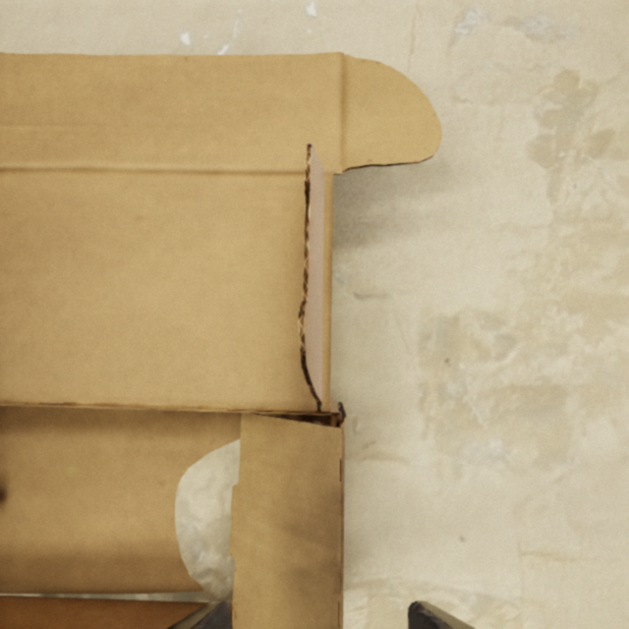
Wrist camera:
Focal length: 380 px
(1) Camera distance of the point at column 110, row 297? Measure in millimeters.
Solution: Approximately 142 millimeters.
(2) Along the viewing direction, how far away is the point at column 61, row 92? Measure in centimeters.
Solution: Close to 15.2 centimeters.
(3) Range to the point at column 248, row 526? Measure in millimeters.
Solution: Roughly 148 millimeters from the viewpoint.
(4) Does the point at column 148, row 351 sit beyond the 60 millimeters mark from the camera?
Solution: Yes.
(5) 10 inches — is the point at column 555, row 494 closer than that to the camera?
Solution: Yes.
